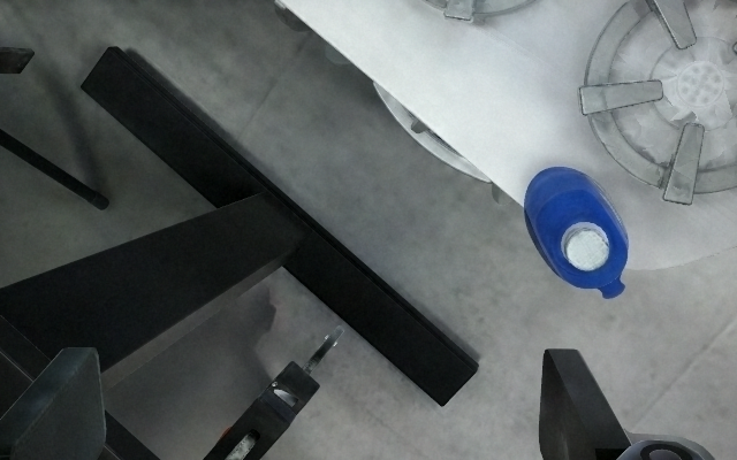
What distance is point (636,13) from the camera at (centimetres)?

47.1cm

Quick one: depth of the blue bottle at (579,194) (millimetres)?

413mm

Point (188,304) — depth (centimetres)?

61.2cm

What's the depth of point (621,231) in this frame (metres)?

0.415m

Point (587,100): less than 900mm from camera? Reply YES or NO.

YES

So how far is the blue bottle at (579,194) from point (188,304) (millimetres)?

327mm

